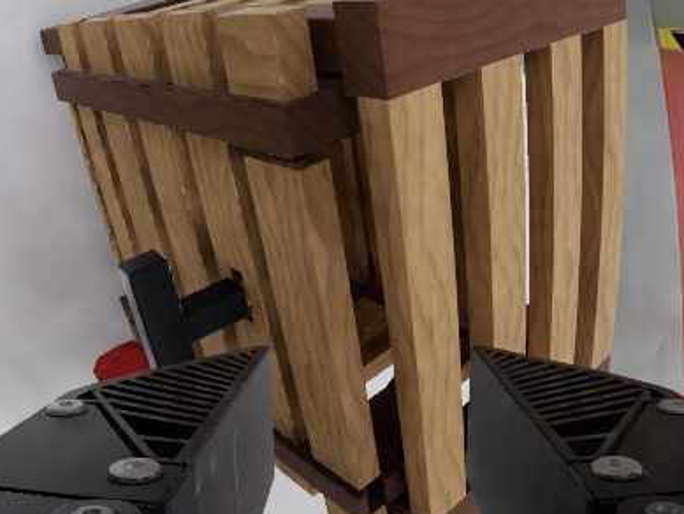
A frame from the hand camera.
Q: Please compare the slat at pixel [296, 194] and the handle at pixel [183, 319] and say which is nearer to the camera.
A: Pretty sure it's the slat.
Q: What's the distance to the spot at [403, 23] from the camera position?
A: Its depth is about 12.5 cm.
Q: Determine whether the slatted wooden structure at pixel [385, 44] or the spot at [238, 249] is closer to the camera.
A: The slatted wooden structure at pixel [385, 44] is closer to the camera.
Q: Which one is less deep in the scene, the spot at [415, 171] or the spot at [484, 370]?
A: The spot at [484, 370] is nearer the lens.
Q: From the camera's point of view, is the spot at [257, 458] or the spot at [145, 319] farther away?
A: The spot at [145, 319] is further away.
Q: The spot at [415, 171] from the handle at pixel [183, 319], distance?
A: My estimate is 8.1 cm.
